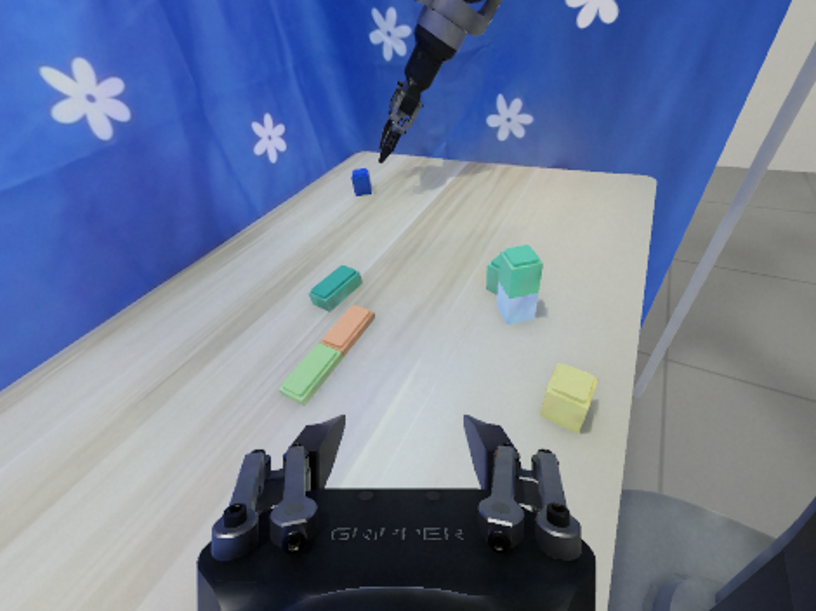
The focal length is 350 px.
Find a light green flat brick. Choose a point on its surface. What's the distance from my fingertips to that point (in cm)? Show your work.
Where the fingertips would meet: at (404, 417), depth: about 19.8 cm
Light green flat brick: at (318, 372), depth: about 34.6 cm
Forward = object depth - fingertip depth = 34.6 - 19.8 = 14.8 cm
Right of the fingertips: about -8.8 cm
Down from the fingertips: about 1.2 cm
Straight-line distance = sqrt(forward^2 + right^2 + down^2) = sqrt(14.8^2 + (-8.8)^2 + 1.2^2) = 17.3 cm
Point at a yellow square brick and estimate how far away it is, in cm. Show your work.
Position in the image: (565, 410)
Opposite edges: (557, 423), (579, 369)
Apparent size = sqrt((579 - 557)^2 + (423 - 369)^2) = 58 px
True size: about 5.0 cm
Depth = focal length * true size / apparent size = 350 * 5.0 / 58 = 30.2 cm
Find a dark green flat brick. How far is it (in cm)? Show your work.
Position in the image: (348, 276)
Opposite edges: (315, 305), (355, 269)
Apparent size = sqrt((355 - 315)^2 + (305 - 269)^2) = 54 px
True size: about 6.8 cm
Depth = focal length * true size / apparent size = 350 * 6.8 / 54 = 44.1 cm
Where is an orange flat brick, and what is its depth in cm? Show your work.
Position in the image: (355, 323)
Opposite edges: (332, 348), (364, 309)
Apparent size = sqrt((364 - 332)^2 + (348 - 309)^2) = 50 px
True size: about 5.9 cm
Depth = focal length * true size / apparent size = 350 * 5.9 / 50 = 41.3 cm
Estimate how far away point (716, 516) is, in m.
0.622
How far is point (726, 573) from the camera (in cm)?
55.1
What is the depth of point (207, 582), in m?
0.074
